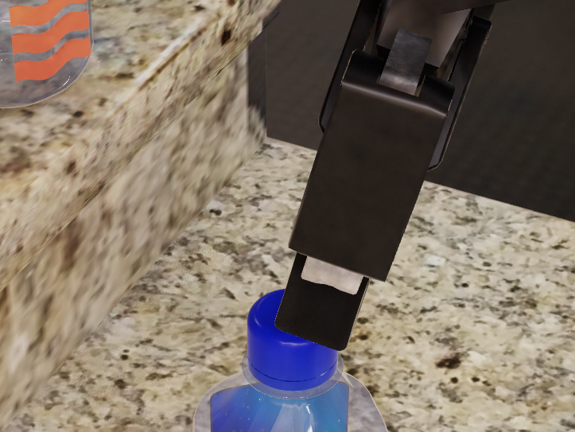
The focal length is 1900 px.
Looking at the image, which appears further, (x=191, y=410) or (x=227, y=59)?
(x=227, y=59)

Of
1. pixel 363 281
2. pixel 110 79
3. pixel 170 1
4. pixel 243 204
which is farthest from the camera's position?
pixel 243 204

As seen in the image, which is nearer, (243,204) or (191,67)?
(191,67)

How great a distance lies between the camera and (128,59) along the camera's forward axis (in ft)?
2.762

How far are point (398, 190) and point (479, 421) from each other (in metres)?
0.375

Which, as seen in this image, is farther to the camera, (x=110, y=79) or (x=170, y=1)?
(x=170, y=1)

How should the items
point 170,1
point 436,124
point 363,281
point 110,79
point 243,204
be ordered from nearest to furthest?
1. point 436,124
2. point 363,281
3. point 110,79
4. point 170,1
5. point 243,204

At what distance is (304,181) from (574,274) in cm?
15.0

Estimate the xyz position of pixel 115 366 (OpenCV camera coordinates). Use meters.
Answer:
(-0.077, 0.068, 0.856)

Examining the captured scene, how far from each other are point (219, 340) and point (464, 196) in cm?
16.8

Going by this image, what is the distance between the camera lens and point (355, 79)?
1.499 ft

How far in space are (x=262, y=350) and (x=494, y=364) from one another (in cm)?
28.5

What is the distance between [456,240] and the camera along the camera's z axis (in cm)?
93.5

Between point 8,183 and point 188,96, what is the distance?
13.0 centimetres

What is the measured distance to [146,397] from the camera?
2.753ft

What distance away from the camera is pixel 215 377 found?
33.48 inches

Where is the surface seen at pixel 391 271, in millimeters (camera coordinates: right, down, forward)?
(50, 27, 915)

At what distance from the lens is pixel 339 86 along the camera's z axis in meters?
0.504

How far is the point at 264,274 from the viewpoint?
0.912 meters

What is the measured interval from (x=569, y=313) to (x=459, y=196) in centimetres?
10.5

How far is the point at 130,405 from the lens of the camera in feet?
2.739

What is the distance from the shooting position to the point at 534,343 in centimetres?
87.1

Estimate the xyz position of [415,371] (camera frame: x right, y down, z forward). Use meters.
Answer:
(0.058, 0.070, 0.854)
